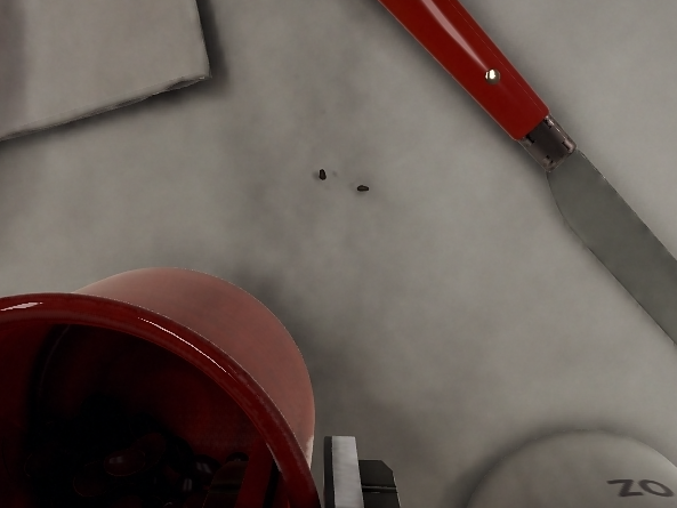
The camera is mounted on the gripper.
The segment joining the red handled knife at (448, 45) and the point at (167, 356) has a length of 12.1 cm.
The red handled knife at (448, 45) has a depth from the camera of 22.7 cm.
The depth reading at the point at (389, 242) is 24.5 cm.
